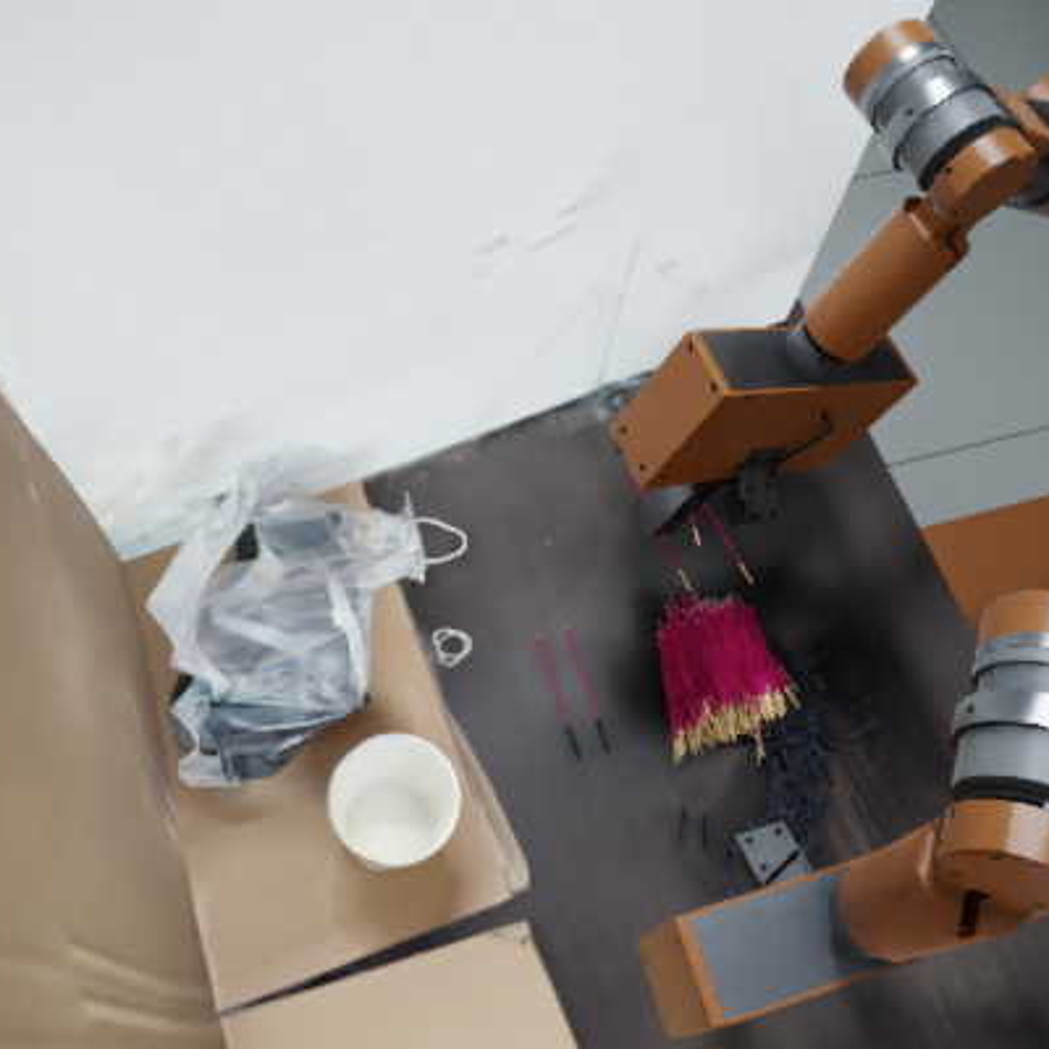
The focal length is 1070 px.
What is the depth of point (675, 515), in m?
0.690
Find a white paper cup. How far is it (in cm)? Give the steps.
Pixel: (415, 801)
Edges: (346, 753), (440, 846)
Apparent span = √((440 - 346)² + (846 - 753)²) = 132 px
Actual span ≈ 7.7 cm
Distance = focal length · actual span / apparent span = 1070 · 7.7 / 132 = 62.4 cm
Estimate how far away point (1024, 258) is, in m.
1.974
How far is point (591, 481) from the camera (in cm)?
82.6
